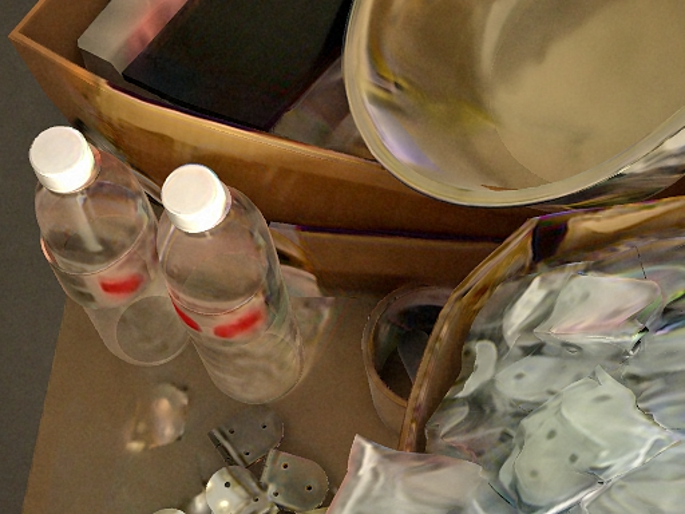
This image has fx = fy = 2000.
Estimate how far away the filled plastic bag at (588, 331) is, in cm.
98.8
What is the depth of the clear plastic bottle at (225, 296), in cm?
111.5
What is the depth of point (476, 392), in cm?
94.4
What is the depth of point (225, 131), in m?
1.051
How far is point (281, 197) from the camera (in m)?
1.095
